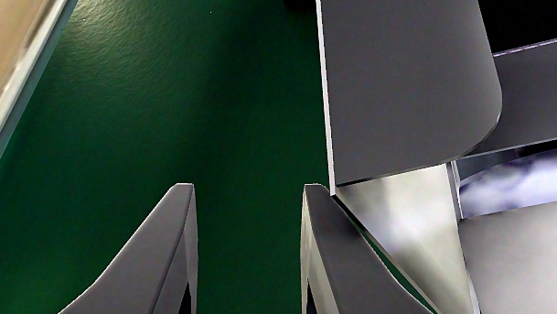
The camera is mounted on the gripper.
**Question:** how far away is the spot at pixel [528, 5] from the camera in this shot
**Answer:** 23.8 centimetres

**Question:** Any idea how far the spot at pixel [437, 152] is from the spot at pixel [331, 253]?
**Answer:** 1.7 centimetres

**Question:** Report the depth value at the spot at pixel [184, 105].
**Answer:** 57.1 centimetres

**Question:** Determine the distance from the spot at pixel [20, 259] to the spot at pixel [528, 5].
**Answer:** 40.5 centimetres

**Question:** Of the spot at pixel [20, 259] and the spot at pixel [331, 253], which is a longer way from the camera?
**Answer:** the spot at pixel [20, 259]

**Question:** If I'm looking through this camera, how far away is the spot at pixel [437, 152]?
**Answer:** 8.7 centimetres

